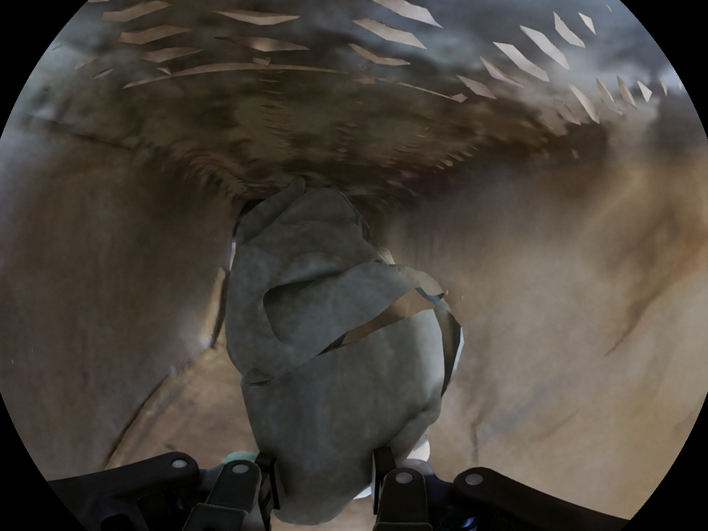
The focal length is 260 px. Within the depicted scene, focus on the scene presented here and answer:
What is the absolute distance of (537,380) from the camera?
134 mm

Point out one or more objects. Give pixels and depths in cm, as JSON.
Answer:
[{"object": "crumpled cloth", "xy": [371, 407], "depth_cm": 7.8}]

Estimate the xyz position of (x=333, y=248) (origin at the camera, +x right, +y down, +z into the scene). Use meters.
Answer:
(-0.012, -0.010, 0.148)

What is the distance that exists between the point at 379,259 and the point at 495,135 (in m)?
0.12

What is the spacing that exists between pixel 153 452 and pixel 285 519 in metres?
0.15

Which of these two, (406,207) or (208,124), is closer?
(208,124)

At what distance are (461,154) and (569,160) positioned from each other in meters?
0.08

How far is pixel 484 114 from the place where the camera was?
0.11 m

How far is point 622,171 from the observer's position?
0.08 meters

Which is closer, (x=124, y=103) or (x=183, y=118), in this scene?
(x=124, y=103)

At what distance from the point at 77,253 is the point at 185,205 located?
151 millimetres

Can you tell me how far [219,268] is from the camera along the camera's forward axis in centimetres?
35.6

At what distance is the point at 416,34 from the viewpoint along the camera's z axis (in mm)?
64

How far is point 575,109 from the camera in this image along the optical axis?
7.5cm

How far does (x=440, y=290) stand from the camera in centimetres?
13.8

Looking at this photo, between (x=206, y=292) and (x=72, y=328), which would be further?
(x=206, y=292)

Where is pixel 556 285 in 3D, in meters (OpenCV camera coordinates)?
(0.133, 0.013, 0.133)

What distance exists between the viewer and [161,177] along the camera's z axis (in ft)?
0.57
